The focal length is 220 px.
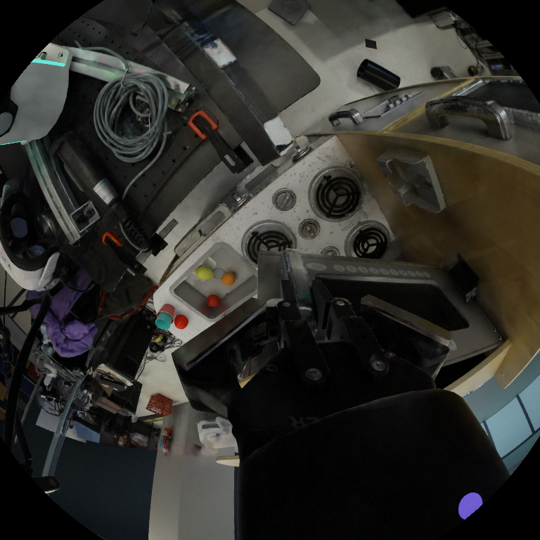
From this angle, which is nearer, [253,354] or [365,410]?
[365,410]

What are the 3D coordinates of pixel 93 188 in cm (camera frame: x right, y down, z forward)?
(-27.2, -12.5, 24.2)

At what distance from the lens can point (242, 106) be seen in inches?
9.49

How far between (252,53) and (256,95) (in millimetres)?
70

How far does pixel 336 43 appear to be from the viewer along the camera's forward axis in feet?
1.858

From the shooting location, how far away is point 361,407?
0.123ft

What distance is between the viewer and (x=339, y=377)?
0.071m

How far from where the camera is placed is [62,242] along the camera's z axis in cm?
29.2

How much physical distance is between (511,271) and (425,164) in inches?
5.35

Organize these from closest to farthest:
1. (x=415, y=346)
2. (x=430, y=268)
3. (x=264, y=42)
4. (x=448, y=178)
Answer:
(x=415, y=346)
(x=448, y=178)
(x=264, y=42)
(x=430, y=268)

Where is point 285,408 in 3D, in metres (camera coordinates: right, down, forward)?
(0.005, 0.044, 0.060)

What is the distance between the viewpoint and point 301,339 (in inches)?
3.33

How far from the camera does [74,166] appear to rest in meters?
0.213

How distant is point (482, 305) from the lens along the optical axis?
0.650 ft

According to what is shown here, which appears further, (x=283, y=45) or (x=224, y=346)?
(x=283, y=45)

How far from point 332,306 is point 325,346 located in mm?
36

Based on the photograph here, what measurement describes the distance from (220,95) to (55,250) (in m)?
0.362

